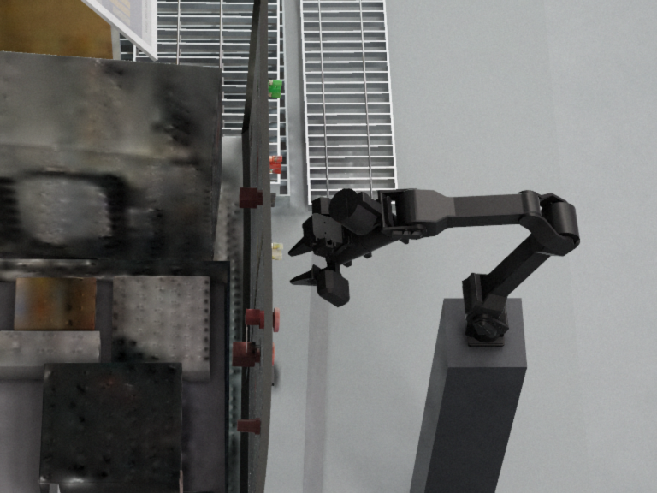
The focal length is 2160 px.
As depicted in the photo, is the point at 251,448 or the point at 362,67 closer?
the point at 251,448

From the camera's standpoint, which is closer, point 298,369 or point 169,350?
point 169,350

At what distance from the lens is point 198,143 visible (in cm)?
359.4

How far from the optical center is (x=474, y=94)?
16.857ft

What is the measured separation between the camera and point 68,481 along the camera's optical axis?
11.671 feet

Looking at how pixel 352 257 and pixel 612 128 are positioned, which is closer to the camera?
pixel 352 257

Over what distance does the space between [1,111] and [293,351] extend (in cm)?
132.3

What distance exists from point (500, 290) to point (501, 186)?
4.435 ft

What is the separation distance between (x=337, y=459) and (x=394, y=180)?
0.71 meters

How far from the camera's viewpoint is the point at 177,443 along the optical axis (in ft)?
11.82

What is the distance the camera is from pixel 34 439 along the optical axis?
12.093ft

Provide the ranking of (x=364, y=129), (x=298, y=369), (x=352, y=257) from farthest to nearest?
(x=364, y=129) → (x=298, y=369) → (x=352, y=257)

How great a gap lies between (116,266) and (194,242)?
144mm

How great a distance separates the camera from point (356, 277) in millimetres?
4863

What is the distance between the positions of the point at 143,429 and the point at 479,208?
678mm

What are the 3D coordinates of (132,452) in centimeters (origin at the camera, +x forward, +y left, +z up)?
(359.0, 32.6, -34.2)

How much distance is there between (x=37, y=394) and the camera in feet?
12.24

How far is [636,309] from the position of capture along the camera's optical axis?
4851 millimetres

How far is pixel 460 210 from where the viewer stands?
3.47 meters

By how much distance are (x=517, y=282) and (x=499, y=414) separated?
0.39 m

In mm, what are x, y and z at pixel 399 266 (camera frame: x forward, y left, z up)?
(4883, -159, -45)

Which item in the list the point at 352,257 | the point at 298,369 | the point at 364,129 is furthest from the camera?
the point at 364,129

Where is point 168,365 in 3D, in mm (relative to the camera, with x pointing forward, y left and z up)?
(3677, 273, -203)
